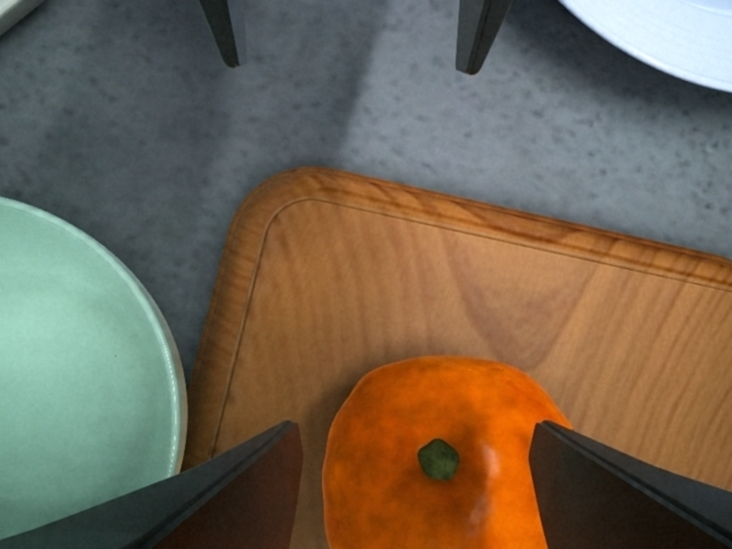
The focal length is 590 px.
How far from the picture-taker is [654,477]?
0.069 m

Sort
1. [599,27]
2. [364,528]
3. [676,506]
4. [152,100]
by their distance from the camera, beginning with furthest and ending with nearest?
1. [152,100]
2. [599,27]
3. [364,528]
4. [676,506]

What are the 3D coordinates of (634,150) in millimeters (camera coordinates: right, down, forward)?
(113, -53, 245)

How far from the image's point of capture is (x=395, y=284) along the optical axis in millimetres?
218

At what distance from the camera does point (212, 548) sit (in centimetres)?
6.6

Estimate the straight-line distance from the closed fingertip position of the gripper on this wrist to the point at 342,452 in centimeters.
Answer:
4.4

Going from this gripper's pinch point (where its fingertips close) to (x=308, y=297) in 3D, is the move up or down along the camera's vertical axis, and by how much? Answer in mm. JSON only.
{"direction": "up", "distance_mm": 23}

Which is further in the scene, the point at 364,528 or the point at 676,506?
the point at 364,528

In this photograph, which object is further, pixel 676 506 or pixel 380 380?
pixel 380 380

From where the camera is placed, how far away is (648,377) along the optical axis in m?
0.216

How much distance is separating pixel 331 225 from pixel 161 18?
11.5 cm

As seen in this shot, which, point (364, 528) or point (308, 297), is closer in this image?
point (364, 528)

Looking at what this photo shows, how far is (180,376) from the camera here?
0.180 metres

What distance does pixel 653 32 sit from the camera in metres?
0.214

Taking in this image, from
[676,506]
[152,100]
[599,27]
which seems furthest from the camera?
[152,100]

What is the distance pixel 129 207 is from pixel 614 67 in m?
0.209

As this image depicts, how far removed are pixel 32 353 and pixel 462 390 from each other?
166 mm

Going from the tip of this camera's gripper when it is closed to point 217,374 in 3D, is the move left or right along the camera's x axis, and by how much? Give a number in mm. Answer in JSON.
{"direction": "left", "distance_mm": 62}

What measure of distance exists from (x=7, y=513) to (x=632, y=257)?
0.247 m

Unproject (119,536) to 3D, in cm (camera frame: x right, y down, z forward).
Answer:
(-2.1, 2.2, 5.2)

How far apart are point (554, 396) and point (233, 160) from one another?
0.504ft

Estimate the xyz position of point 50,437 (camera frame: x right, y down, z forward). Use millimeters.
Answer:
(-114, 59, 222)

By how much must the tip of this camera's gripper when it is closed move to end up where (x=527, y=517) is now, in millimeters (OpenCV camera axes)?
(28, 25, 21)

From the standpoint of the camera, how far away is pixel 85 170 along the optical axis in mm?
239

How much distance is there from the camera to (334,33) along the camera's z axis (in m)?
0.248

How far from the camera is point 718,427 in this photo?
21.4 cm

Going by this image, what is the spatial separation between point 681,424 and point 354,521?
5.42 inches
